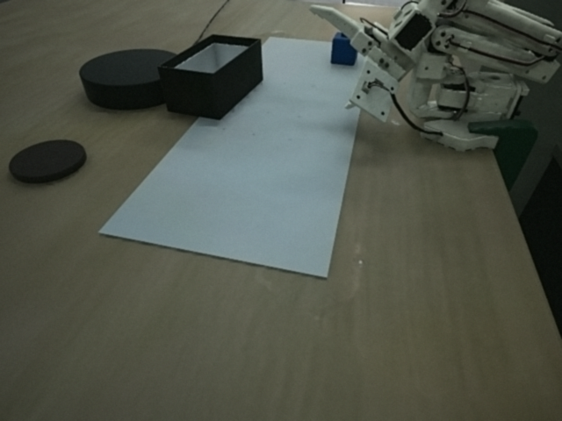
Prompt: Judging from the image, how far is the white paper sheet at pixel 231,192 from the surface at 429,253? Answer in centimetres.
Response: About 20 cm, straight-line.

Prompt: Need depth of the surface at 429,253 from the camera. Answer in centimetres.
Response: 34 cm from the camera.

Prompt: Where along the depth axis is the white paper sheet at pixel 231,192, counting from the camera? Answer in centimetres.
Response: It's about 39 cm away.

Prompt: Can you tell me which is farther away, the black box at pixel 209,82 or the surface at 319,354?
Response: Probably the black box at pixel 209,82.

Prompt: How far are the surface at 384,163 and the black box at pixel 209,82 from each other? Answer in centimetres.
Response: About 24 cm, straight-line.

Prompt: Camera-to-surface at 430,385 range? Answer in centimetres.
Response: That's 25 cm.

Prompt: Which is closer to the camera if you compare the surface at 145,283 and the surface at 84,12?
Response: Should be the surface at 145,283.

